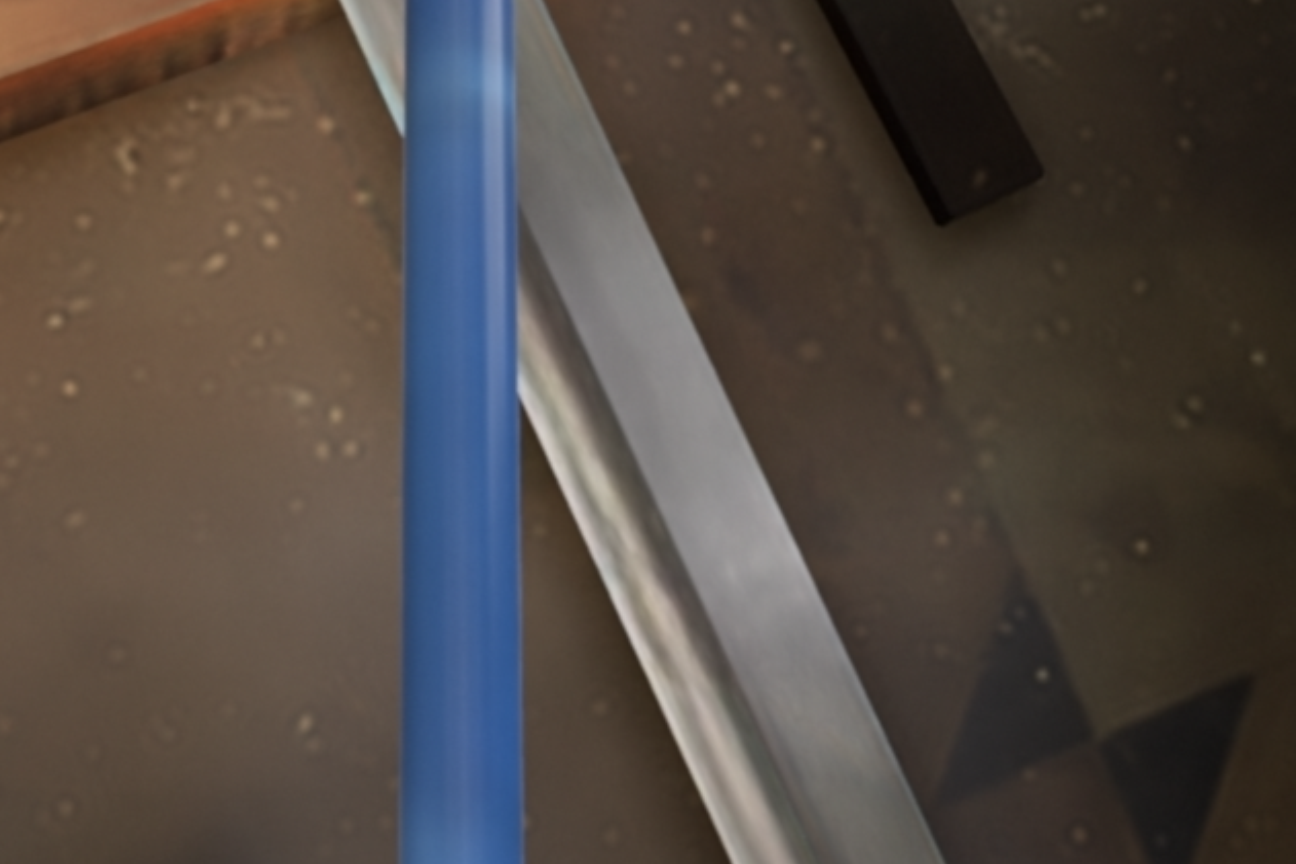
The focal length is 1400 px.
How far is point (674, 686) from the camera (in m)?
0.30
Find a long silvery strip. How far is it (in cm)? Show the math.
Pixel: (834, 836)
Opposite edges: (701, 794), (874, 713)
Apparent span = sqrt((874 - 701)**2 + (794 - 713)**2) = 191 px
True span ~ 4.3 cm
Distance from the camera = focal length * true span / apparent span = 1400 * 4.3 / 191 = 31.5 cm
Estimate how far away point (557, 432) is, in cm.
31.0
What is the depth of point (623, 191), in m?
0.32
